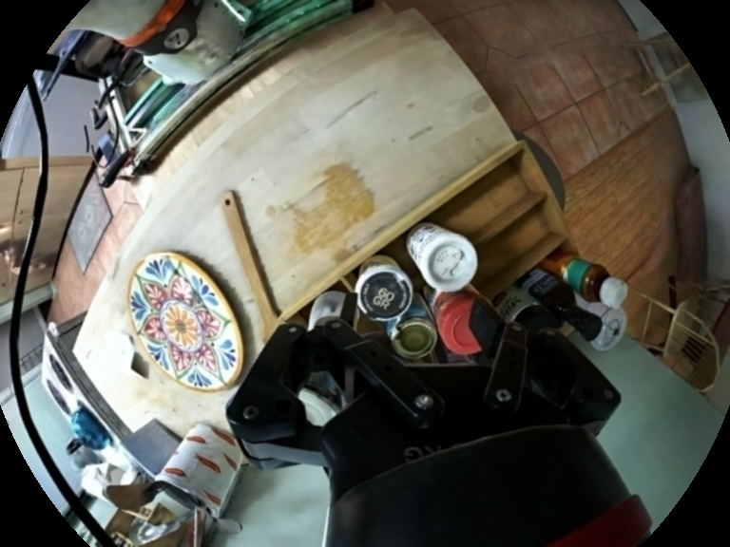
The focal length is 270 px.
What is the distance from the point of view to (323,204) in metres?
0.320

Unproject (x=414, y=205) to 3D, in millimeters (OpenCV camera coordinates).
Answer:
(61, -83, 316)

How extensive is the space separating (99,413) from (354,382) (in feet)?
3.884

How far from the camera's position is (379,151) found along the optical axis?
0.300 metres

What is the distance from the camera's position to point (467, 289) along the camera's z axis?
24.4cm

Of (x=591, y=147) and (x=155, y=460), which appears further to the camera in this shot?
(x=591, y=147)

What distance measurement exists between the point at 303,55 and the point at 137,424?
39.55 inches

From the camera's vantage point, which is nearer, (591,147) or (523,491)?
(523,491)

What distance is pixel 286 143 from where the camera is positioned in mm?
301

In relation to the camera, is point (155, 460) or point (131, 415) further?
point (131, 415)

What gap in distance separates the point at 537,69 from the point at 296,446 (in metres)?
1.755

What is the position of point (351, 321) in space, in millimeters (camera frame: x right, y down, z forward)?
(-7, 23, 125)

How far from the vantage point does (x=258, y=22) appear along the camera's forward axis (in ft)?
0.916

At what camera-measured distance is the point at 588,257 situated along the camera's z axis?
1213 millimetres

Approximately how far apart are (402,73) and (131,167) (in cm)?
47.3

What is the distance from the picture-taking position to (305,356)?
11.1cm

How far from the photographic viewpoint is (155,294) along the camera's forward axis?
36.1 cm
